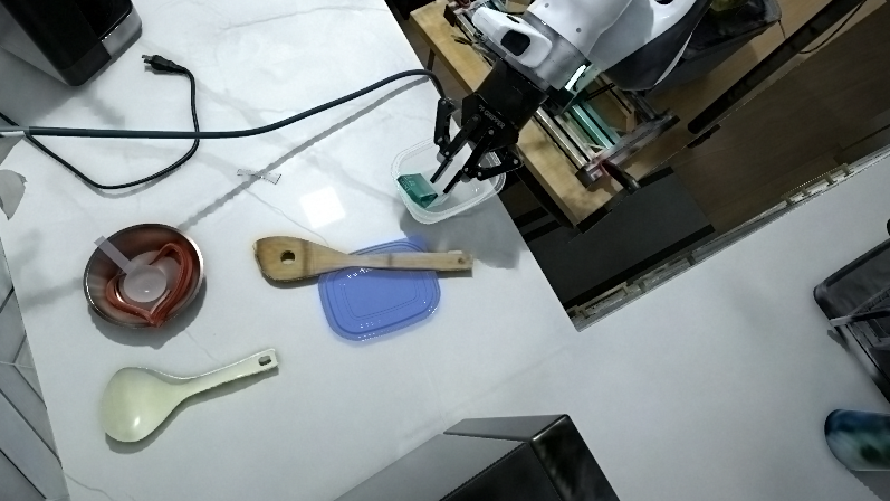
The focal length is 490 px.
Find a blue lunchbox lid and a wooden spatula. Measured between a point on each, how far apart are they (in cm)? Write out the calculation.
Blue lunchbox lid: pixel (402, 296), depth ~ 67.4 cm
Wooden spatula: pixel (314, 261), depth ~ 66.3 cm
Difference in the image plane ~ 12.8 cm
Depth difference = 67.4 - 66.3 = 1.1 cm
Distance = sqrt(difference in the image plane**2 + depth difference**2) = sqrt(12.8**2 + 1.1**2) = 12.8 cm
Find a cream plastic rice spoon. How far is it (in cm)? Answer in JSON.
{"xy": [140, 400], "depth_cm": 57.7}
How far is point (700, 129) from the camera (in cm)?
109.7
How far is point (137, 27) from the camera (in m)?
0.75
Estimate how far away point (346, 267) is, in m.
0.67
